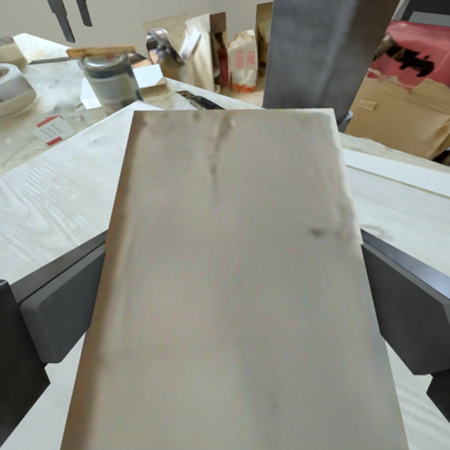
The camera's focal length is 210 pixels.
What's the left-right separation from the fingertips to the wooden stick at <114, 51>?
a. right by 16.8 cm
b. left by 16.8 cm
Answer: b. left by 16.8 cm
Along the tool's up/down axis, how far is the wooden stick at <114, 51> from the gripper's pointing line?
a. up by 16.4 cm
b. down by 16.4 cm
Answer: a. up by 16.4 cm
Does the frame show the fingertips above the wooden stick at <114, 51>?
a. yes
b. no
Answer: b. no
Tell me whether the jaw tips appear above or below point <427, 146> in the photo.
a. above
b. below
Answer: b. below
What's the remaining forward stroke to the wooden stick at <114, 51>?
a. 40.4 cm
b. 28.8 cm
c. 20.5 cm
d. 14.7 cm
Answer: b. 28.8 cm
